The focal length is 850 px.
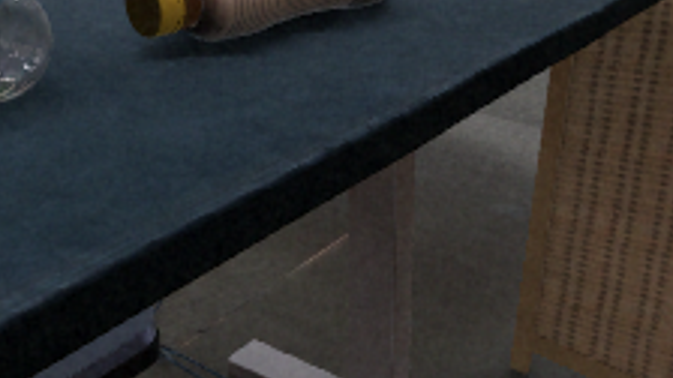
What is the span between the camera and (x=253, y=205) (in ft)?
1.191

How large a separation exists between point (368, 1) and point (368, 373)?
0.751 m

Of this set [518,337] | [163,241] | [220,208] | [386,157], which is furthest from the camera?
[518,337]

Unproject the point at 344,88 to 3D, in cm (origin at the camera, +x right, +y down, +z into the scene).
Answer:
(0.4, -5.8, 48.1)

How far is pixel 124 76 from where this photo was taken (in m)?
0.503

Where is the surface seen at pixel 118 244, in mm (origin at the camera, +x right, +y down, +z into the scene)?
(-80, 20, 318)

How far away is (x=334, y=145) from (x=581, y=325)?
41.11 inches

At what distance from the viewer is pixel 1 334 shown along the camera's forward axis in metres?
0.276

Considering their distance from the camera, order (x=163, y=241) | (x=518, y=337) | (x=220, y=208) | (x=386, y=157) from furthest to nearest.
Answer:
1. (x=518, y=337)
2. (x=386, y=157)
3. (x=220, y=208)
4. (x=163, y=241)

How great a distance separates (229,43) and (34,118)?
0.545 feet

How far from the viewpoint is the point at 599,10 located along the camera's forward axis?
664 mm

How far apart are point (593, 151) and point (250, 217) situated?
3.149 ft

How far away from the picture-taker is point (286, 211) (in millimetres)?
384

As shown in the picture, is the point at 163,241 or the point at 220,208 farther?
the point at 220,208

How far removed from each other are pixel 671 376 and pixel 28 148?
1.115 meters

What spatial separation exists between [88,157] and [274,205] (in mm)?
91

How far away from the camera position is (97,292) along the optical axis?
0.999 feet

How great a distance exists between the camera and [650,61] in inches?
44.20

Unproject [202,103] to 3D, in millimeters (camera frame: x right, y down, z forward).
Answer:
(-72, -47, 459)

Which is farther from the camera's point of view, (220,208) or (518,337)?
(518,337)

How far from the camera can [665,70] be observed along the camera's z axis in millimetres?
1113

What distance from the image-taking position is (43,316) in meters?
0.288
